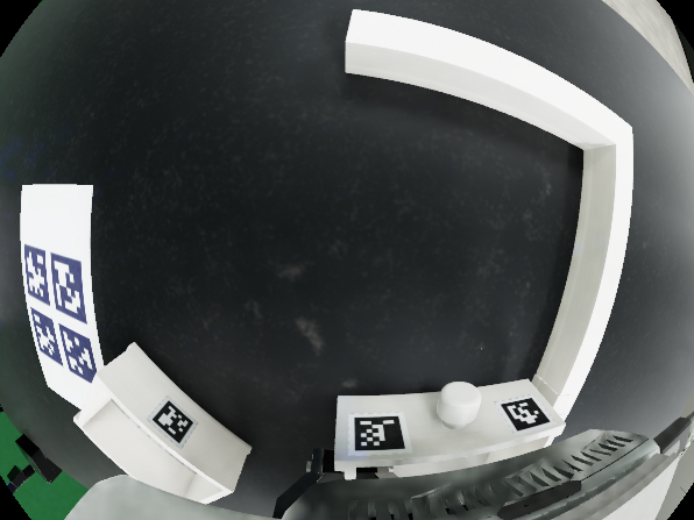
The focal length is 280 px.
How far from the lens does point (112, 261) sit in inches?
5.20

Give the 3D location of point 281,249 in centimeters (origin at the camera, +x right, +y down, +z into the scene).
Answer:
(-3.2, -0.5, 13.2)

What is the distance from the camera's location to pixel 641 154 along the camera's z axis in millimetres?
120

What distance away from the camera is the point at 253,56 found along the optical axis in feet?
0.377

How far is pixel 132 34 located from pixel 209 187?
144 mm

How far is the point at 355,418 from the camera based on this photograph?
113 millimetres

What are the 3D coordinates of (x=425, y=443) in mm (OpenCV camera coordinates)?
(32, 76, 95)

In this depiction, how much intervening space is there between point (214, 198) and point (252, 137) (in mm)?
35

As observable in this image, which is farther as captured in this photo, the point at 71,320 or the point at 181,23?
the point at 71,320

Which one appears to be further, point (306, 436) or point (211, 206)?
point (306, 436)

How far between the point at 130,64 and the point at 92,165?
71 mm

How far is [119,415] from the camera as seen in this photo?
14.3 centimetres

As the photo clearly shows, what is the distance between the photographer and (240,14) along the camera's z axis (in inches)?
4.30

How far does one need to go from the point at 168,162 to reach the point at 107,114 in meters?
0.071

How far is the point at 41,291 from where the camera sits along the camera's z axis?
0.135m

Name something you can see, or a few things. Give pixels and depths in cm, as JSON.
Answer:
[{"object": "white drawer", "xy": [141, 446], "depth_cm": 14.0}]

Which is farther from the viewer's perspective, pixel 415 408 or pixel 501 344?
pixel 501 344

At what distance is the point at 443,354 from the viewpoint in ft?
0.466
